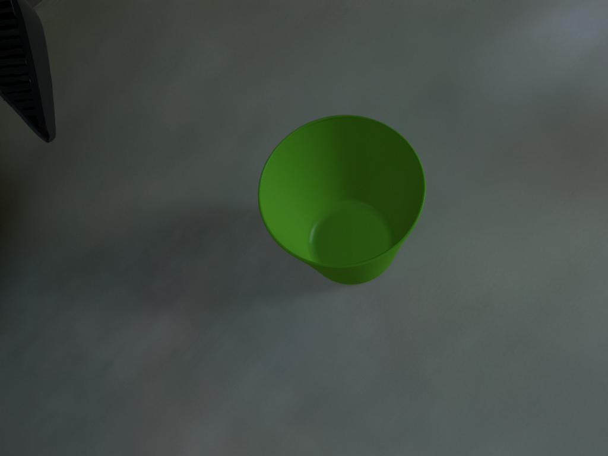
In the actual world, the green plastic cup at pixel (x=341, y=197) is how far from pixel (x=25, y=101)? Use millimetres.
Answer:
The real-world distance between the green plastic cup at pixel (x=341, y=197) and pixel (x=25, y=101) is approximately 181 millimeters.
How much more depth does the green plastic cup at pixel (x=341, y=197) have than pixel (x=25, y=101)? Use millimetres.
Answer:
Taking pixel (x=25, y=101) as the reference, the green plastic cup at pixel (x=341, y=197) is farther away by 121 millimeters.
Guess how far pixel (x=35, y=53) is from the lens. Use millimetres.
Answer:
In this image, the depth of pixel (x=35, y=53) is roughly 175 millimeters.
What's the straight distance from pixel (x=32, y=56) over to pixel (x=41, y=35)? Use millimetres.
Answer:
A straight line from pixel (x=32, y=56) to pixel (x=41, y=35) would be 21 millimeters long.
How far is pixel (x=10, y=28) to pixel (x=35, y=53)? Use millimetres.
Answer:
The Euclidean distance from pixel (x=10, y=28) to pixel (x=35, y=53) measures 11 millimeters.
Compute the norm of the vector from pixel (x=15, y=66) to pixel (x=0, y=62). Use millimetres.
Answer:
The distance of pixel (x=15, y=66) from pixel (x=0, y=62) is about 5 millimeters.
